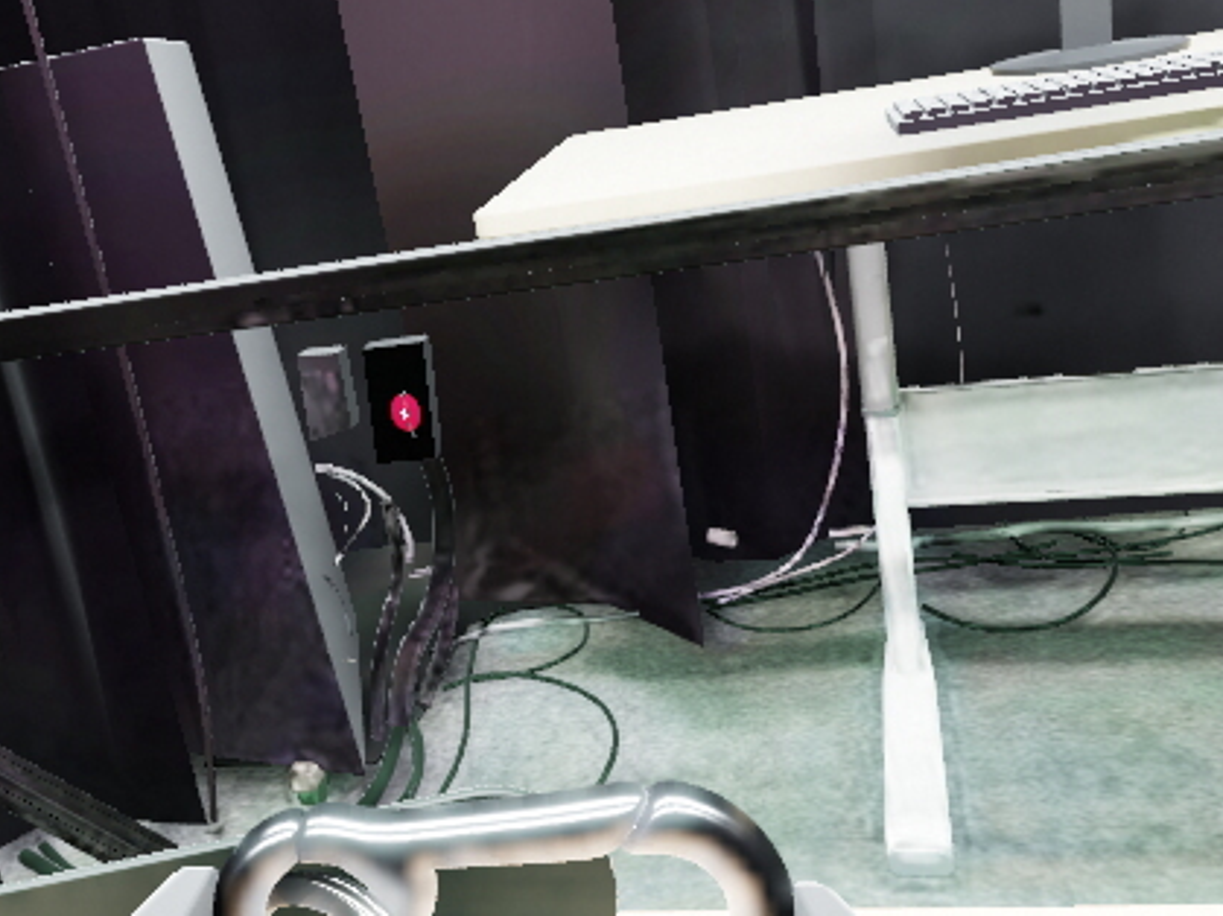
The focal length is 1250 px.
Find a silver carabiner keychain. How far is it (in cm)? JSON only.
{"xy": [518, 824], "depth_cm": 9.9}
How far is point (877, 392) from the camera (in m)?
1.48
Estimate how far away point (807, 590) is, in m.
1.90
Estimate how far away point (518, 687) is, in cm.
179.2
